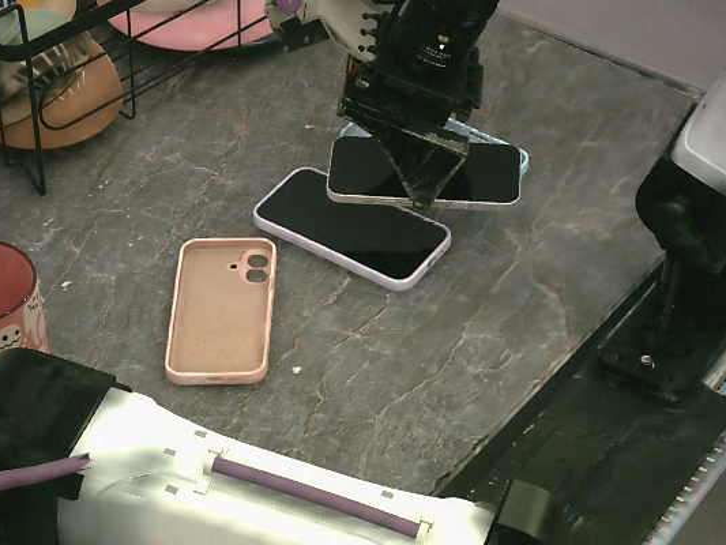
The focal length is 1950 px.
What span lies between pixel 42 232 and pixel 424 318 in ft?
1.04

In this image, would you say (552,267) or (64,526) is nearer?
(64,526)

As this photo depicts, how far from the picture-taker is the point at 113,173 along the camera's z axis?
1.61 meters

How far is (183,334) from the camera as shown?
1463 millimetres

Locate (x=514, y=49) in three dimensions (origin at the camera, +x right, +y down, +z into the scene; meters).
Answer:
(0.134, -0.198, 1.732)

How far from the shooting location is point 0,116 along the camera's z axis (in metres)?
1.54

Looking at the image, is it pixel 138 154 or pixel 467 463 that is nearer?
pixel 467 463

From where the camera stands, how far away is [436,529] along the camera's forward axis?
0.82 m

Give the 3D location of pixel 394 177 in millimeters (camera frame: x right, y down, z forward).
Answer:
(24, -72, 1482)

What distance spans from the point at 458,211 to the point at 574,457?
0.28 meters

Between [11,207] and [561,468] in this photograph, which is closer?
[561,468]

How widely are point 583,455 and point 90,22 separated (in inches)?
20.04

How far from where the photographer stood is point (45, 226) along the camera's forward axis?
5.119 feet

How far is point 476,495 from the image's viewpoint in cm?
134.7

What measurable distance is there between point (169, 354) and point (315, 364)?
0.355ft

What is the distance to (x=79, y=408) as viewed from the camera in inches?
33.43

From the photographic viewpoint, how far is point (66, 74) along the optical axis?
5.010 ft

